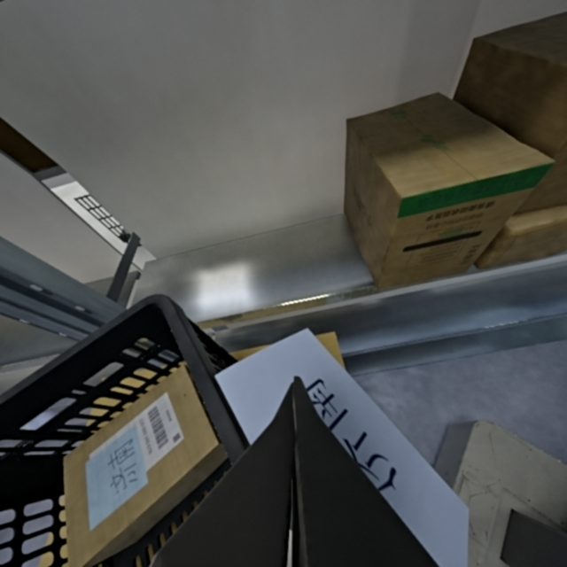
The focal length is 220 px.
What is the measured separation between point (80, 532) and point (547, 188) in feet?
2.246

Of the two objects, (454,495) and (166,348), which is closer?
(454,495)

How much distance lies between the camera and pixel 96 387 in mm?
281

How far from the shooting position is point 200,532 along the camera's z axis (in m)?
0.036

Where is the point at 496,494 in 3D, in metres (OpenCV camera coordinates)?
(0.605, 0.600, 0.616)

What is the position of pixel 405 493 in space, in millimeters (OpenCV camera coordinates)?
(96, 165, 171)

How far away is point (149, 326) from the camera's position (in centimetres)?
27.7

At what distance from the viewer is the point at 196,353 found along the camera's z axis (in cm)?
20.9

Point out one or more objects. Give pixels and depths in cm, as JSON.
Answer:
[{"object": "brown box", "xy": [434, 159], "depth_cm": 24.4}]

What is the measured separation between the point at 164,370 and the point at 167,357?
207 mm

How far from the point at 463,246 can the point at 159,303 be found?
15.69 inches

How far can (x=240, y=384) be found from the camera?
193 millimetres

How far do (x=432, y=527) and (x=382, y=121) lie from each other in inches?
17.48

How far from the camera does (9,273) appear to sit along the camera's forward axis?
0.257 metres

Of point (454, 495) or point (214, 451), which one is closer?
point (454, 495)

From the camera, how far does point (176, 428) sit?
30.4 cm

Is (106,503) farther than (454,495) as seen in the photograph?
Yes

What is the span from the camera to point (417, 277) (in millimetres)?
347
